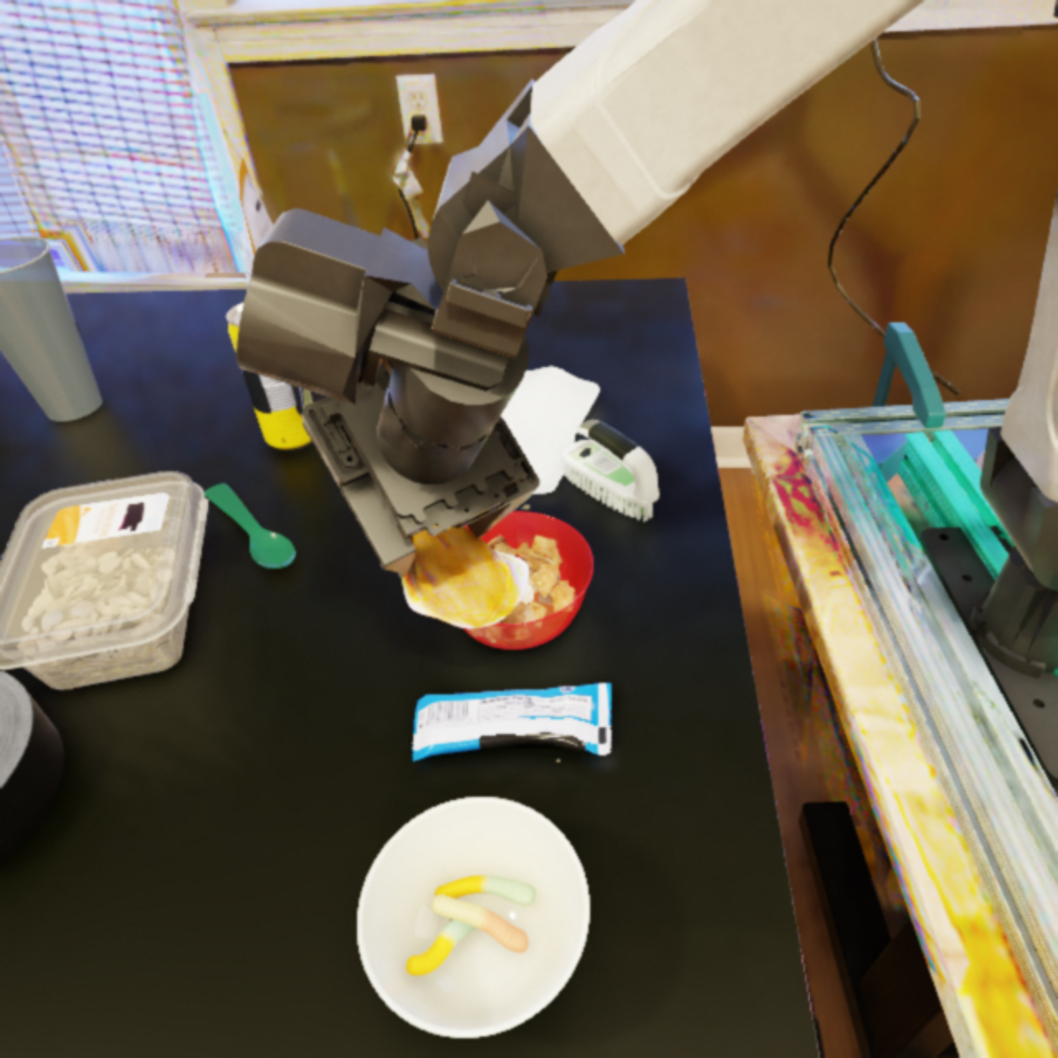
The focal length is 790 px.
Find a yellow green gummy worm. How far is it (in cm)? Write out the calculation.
Location: (518, 888)
Edges: (446, 883), (535, 893)
Apparent span = √((535 − 446)² + (893 − 883)²) = 90 px
True span ≈ 5.0 cm
Depth = focal length × true span / apparent span = 790 × 5.0 / 90 = 43.9 cm
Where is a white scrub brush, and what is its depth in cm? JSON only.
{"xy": [625, 483], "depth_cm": 68.5}
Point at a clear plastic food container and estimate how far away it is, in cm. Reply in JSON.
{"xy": [98, 566], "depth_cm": 58.4}
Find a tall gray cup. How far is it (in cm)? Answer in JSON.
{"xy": [43, 341], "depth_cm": 79.0}
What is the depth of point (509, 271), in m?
0.29
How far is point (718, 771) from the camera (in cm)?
50.6
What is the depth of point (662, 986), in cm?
41.6
